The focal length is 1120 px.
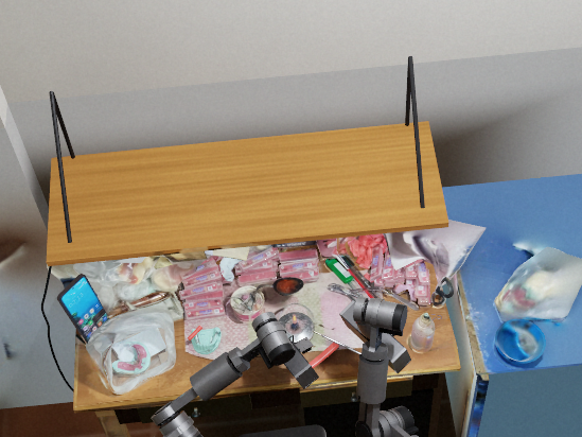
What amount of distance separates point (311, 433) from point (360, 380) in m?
0.403

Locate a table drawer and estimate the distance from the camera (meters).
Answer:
(334, 395), 2.594 meters

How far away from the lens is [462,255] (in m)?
2.628

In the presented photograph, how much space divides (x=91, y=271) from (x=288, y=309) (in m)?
0.474

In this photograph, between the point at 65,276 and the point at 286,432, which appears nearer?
the point at 286,432

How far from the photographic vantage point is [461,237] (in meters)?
2.632

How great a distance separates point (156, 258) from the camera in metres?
2.677

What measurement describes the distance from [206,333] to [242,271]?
6.97 inches

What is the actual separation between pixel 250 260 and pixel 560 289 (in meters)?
0.726

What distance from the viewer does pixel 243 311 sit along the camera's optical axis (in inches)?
103.20

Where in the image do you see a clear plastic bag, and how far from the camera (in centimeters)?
(168,360), 256.8 centimeters

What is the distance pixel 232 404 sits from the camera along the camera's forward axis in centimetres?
259.6

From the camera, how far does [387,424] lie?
90.87 inches

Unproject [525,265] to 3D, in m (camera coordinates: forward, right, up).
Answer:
(2.610, 0.545, -0.110)

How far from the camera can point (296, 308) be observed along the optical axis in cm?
265.5

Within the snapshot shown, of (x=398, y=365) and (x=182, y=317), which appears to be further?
(x=182, y=317)

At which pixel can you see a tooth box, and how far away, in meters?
(198, 290), 2.666 meters

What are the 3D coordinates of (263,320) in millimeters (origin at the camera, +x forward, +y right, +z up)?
(2247, -55, -205)

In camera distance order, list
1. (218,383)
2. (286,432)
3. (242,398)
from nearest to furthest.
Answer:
(286,432) < (218,383) < (242,398)

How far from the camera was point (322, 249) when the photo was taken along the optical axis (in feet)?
8.905
